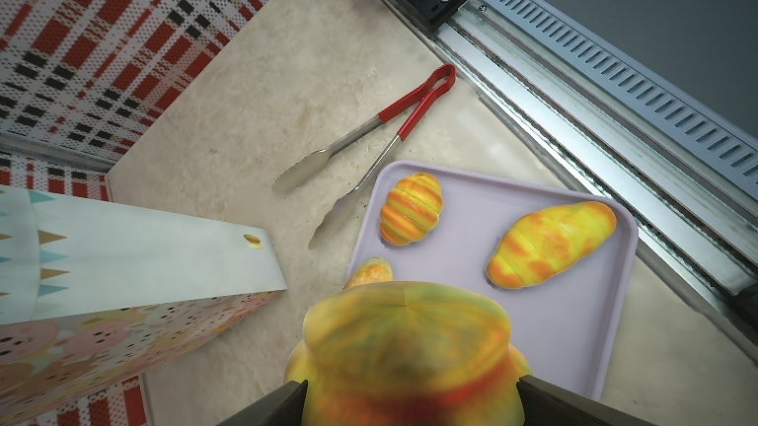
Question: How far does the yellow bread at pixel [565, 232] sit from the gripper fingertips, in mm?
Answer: About 229 mm

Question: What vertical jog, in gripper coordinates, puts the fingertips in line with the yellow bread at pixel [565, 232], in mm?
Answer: 28 mm up

